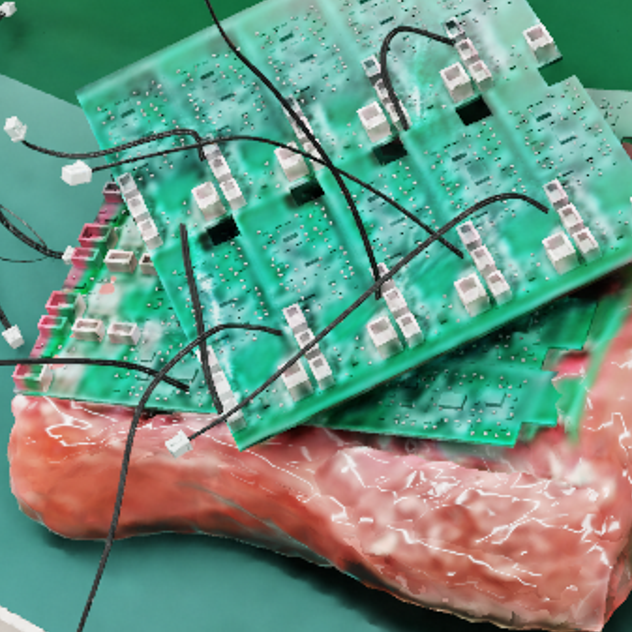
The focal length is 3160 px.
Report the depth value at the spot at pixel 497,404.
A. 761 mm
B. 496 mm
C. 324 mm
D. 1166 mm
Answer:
A
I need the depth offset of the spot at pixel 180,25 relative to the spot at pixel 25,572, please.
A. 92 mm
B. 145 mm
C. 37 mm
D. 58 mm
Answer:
B
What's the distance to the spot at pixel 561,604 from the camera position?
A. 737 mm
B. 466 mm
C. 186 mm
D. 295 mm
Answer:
A
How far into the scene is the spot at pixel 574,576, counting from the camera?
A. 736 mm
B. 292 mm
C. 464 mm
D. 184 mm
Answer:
A
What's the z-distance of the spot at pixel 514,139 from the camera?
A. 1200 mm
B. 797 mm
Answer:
B
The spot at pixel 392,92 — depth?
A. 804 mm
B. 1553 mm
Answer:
A
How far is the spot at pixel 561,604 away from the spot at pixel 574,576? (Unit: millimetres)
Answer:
7 mm
